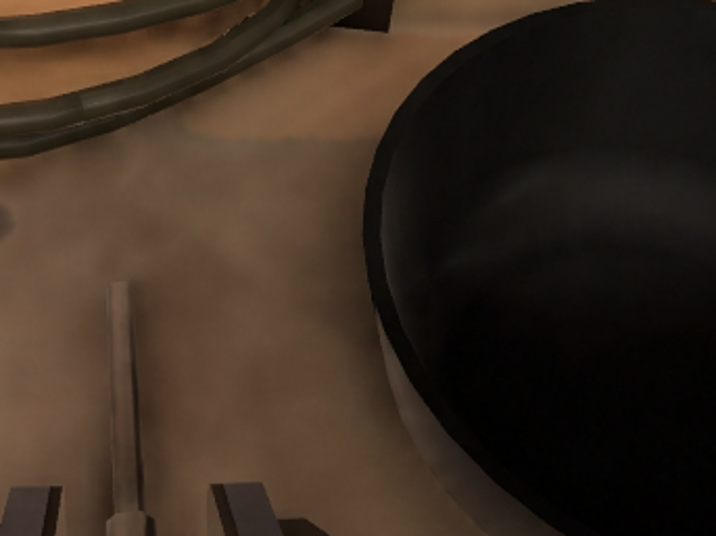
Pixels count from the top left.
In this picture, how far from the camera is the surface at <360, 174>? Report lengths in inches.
It's 9.2 inches away.
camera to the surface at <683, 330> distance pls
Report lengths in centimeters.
Maybe 22.0 centimeters.
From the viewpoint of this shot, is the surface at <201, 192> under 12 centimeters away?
No.
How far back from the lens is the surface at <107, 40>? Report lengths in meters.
Its depth is about 0.244 meters.
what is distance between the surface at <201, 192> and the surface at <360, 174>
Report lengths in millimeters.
Roughly 30 millimeters in a straight line.
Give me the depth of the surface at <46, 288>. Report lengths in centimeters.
Roughly 20.8 centimeters from the viewpoint.
